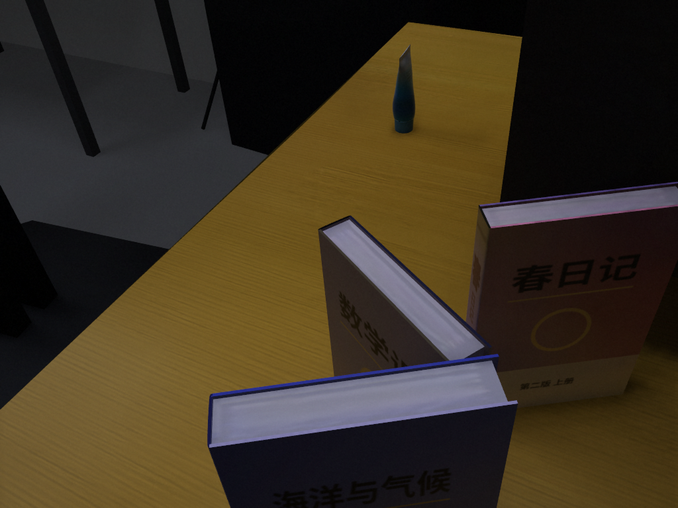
Operator: Between the surface at (667, 10) and the surface at (73, 270), which is nearer the lens?
(A) the surface at (667, 10) (B) the surface at (73, 270)
Robot: (A) the surface at (667, 10)
Operator: Now find how far the surface at (392, 298) is from the surface at (563, 147).
(A) 96 cm (B) 12 cm (C) 48 cm (D) 24 cm
Robot: (D) 24 cm
Operator: For the log: distance between the surface at (490, 405) and the surface at (667, 10)?
(A) 32 cm (B) 15 cm
Robot: (A) 32 cm
Operator: Taking the surface at (392, 298) as the closer one, how much farther is the surface at (563, 147)?
(A) 26 cm (B) 13 cm
Robot: (B) 13 cm
Operator: Could you work out the distance between the surface at (387, 493) and the surface at (563, 226)?
(A) 23 cm (B) 39 cm
Robot: (A) 23 cm
Operator: The surface at (490, 405) or the surface at (563, 226), farther from camera?
(A) the surface at (490, 405) (B) the surface at (563, 226)
Robot: (B) the surface at (563, 226)
